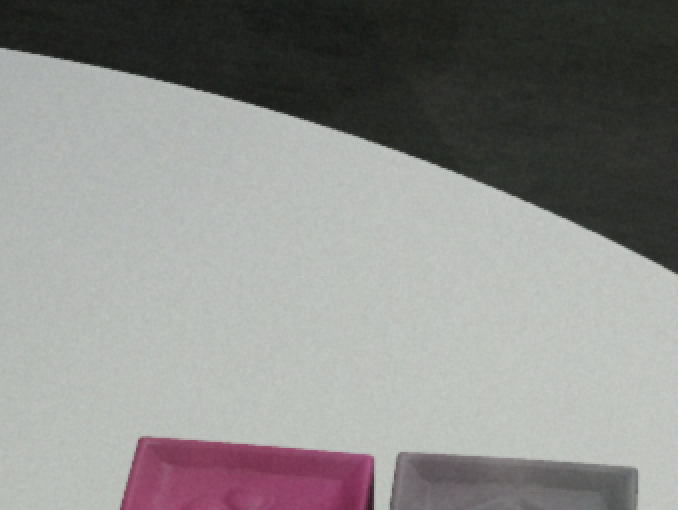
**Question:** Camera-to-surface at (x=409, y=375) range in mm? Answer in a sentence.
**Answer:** The surface at (x=409, y=375) sits about 1001 mm away.

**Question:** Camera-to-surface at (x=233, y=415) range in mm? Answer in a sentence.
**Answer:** The surface at (x=233, y=415) sits about 986 mm away.

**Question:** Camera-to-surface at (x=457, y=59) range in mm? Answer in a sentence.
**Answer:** The surface at (x=457, y=59) sits about 2544 mm away.

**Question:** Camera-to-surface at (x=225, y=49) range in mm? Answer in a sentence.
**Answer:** The surface at (x=225, y=49) sits about 2548 mm away.

